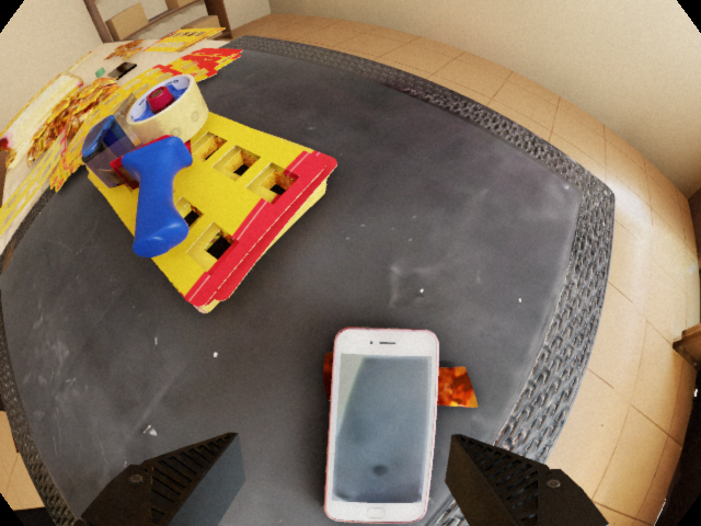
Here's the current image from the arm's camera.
Q1. Whether the yellow cardboard sheet at (x=200, y=186) is to the gripper's right.
A1. No.

Q2. Whether the spot at (x=385, y=122) is to the gripper's right.
A2. Yes.

Q3. Whether the white phone at (x=388, y=374) is to the gripper's right.
A3. Yes.

Q4. Whether the spot at (x=454, y=330) is to the gripper's right.
A4. Yes.

Q5. Whether the spot at (x=543, y=310) is to the gripper's right.
A5. Yes.

Q6. Measure how far the yellow cardboard sheet at (x=200, y=186) sits above or below the gripper's centerline in the wrist view. Give it in cm. Tell me briefly.
A6. Target offset 17 cm up.

Q7. Give the along-axis distance from the fingertip plane to the white phone at (x=388, y=374). Give it in cm. Tell me briefly.
A7. Close to 5 cm.

